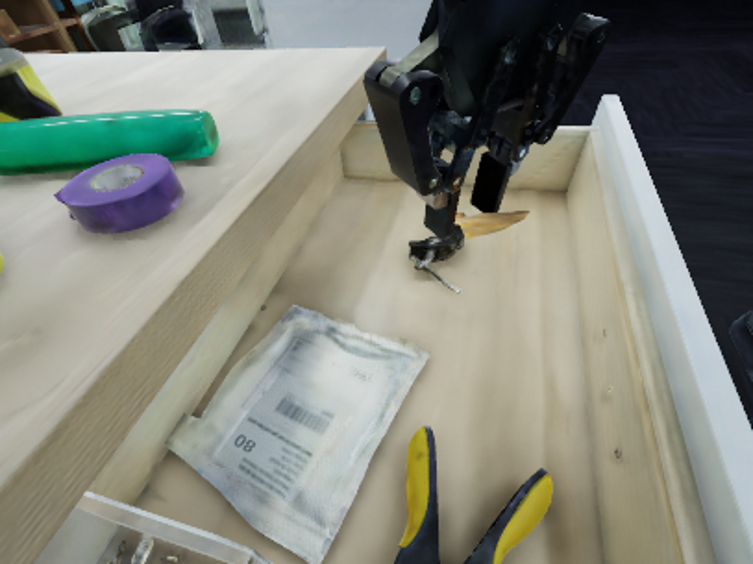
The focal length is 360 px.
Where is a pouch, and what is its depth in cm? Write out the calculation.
Location: (319, 446)
Endpoints: (238, 511), (339, 318)
Size in pixels = √((339 - 238)² + (511 - 318)²) = 218 px
Actual size ≈ 18.6 cm
Depth = focal length × actual size / size in pixels = 360 × 18.6 / 218 = 30.7 cm
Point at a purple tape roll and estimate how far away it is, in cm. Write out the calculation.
Location: (148, 178)
Endpoints: (72, 220), (173, 169)
Size in pixels = √((173 - 72)² + (220 - 169)²) = 113 px
Actual size ≈ 7.9 cm
Depth = focal length × actual size / size in pixels = 360 × 7.9 / 113 = 25.2 cm
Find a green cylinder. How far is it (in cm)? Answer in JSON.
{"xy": [36, 137], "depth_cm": 28.4}
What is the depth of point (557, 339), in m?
0.341
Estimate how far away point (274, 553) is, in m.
0.245
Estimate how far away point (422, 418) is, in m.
0.300
